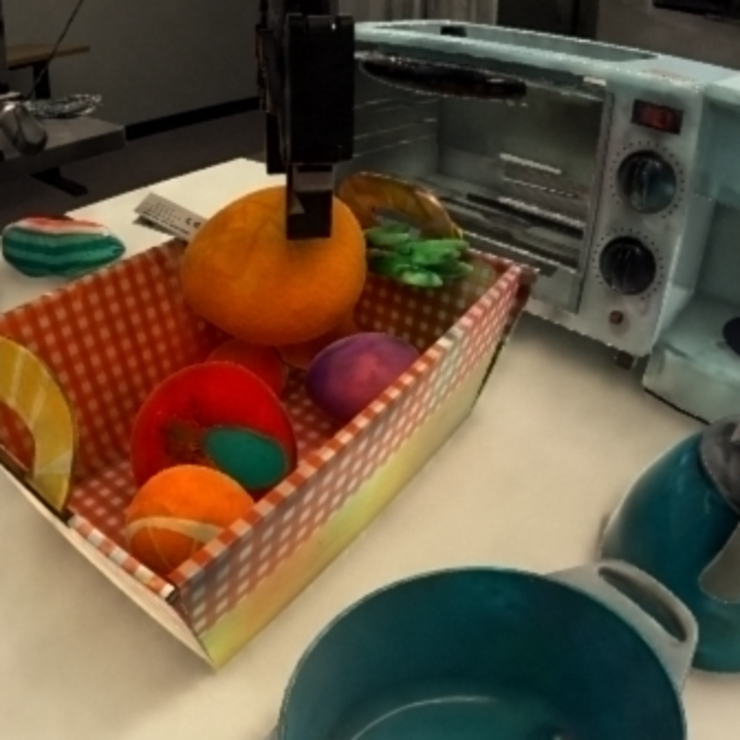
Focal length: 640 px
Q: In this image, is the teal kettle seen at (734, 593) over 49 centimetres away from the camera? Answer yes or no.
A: no
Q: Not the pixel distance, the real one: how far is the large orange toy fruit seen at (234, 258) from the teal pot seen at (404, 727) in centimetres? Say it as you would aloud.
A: twenty-two centimetres
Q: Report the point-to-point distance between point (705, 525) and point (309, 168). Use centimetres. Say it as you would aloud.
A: twenty-two centimetres
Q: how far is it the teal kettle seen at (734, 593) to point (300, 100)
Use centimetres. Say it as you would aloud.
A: twenty-six centimetres
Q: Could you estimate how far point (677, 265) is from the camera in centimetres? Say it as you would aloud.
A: thirty-six centimetres
